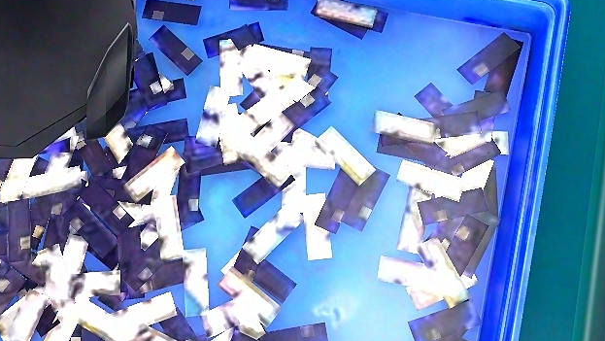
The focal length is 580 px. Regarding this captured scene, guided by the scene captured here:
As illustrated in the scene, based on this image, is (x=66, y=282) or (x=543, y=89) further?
(x=66, y=282)

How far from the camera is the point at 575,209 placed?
0.299m

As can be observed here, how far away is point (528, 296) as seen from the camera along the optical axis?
0.956 ft

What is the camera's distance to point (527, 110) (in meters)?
0.288

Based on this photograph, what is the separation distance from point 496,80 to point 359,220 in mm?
104

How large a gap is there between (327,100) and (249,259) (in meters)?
0.094

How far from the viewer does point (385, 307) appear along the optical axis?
287 millimetres

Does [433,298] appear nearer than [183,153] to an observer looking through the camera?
Yes

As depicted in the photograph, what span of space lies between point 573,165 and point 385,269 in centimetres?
11.4

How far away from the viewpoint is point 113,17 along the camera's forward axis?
0.114 meters

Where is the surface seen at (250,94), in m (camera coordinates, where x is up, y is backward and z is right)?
(0.041, -0.318, -0.029)

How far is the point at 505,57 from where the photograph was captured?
0.307 metres

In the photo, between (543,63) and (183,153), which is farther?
(183,153)

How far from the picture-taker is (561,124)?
0.309 m

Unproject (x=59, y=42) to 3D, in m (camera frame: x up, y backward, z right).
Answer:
(0.024, -0.110, -0.046)

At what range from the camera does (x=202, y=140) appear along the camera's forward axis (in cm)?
31.1

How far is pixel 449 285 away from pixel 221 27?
186mm

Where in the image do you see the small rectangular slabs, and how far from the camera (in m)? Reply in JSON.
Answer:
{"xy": [483, 187], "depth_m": 0.294}
